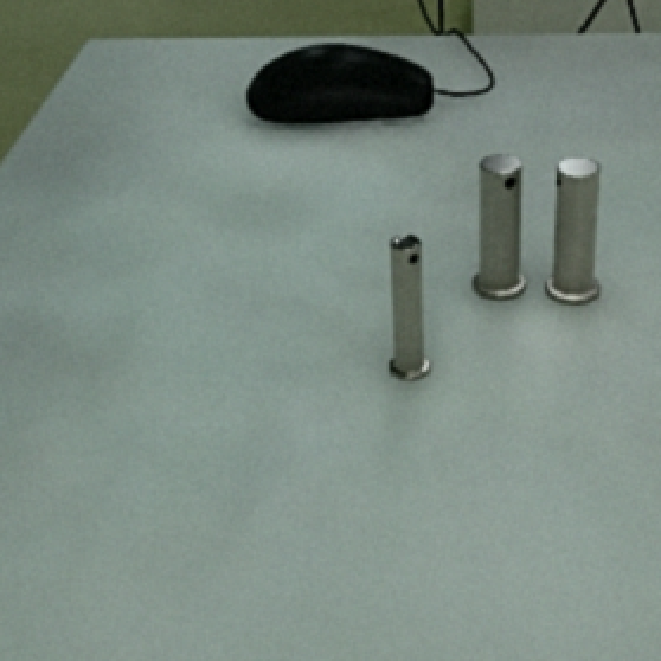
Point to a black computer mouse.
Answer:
[351, 84]

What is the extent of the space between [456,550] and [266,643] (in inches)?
3.00

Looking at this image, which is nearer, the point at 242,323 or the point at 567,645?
the point at 567,645

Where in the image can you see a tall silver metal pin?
(576, 276)

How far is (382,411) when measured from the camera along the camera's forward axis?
1.734ft

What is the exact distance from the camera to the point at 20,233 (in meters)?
0.673

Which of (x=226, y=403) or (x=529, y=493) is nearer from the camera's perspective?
(x=529, y=493)

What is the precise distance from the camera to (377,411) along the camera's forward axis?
52.9 centimetres

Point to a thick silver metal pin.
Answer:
(505, 207)

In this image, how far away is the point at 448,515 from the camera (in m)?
0.474

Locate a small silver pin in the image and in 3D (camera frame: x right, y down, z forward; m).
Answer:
(408, 266), at (0.031, -0.025, 0.515)

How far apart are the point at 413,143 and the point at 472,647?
377 millimetres

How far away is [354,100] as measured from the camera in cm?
74.6

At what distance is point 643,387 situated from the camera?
53.0 cm

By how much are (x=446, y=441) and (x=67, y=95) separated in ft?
1.380

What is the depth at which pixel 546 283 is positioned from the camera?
0.594 meters

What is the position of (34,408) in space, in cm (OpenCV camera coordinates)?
(-12.4, 3.3, 54.5)

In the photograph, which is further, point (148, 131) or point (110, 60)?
point (110, 60)

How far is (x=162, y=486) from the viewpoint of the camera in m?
0.498

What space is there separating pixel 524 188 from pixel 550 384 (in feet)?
0.574

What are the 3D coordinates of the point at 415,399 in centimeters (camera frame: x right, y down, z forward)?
(3.5, 2.8, 53.4)
